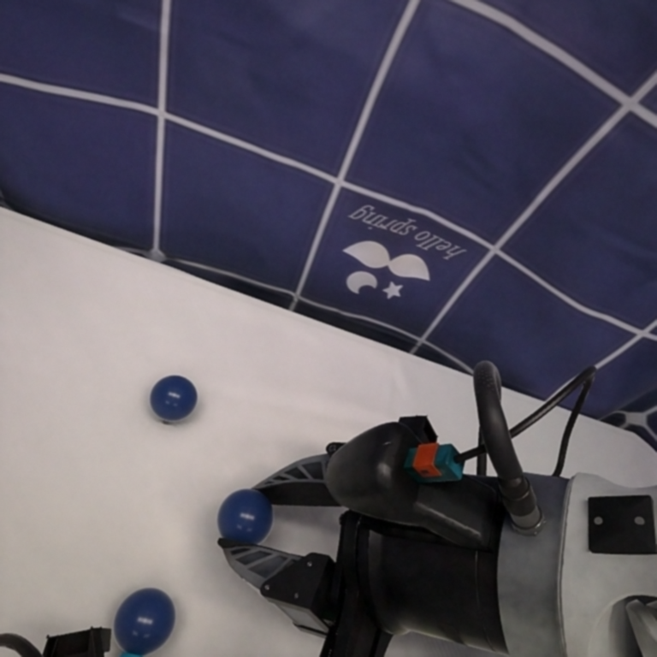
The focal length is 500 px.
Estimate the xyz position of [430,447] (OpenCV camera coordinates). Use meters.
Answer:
(0.038, 0.044, 0.185)

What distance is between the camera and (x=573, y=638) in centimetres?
16.6

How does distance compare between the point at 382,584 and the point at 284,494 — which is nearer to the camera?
the point at 382,584

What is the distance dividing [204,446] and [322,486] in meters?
0.133

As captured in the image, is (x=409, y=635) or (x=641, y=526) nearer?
(x=641, y=526)

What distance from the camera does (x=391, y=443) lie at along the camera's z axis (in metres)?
0.189

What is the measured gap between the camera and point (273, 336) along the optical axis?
464mm

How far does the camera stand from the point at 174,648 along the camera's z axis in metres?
0.304

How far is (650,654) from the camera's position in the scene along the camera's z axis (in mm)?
164

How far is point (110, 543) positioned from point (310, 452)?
15.8 cm

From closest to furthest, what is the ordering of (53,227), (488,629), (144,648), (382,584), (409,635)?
(488,629), (382,584), (144,648), (409,635), (53,227)

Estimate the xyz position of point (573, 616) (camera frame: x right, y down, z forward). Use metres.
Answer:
(0.082, 0.096, 0.166)

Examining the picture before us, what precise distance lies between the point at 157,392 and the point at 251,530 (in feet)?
0.424

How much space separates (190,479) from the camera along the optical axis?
0.365 metres

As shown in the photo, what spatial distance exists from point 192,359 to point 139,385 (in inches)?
1.92

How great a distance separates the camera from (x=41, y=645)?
284mm

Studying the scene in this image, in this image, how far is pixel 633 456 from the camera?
53.8cm
